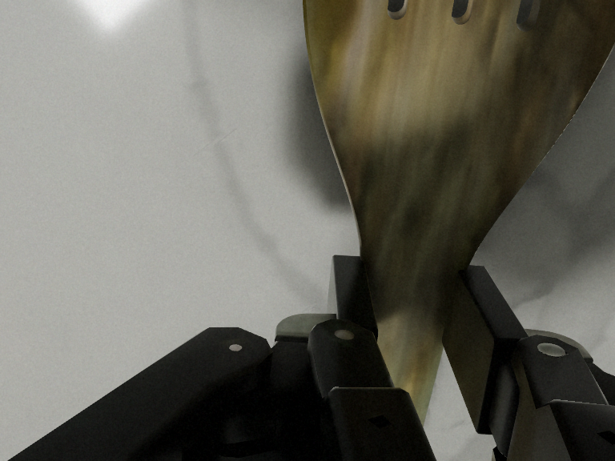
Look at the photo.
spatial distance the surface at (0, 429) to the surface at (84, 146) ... 108 mm
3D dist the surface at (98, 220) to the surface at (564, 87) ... 125 mm
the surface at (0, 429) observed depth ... 235 mm
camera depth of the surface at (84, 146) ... 187 mm
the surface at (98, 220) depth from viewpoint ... 198 mm
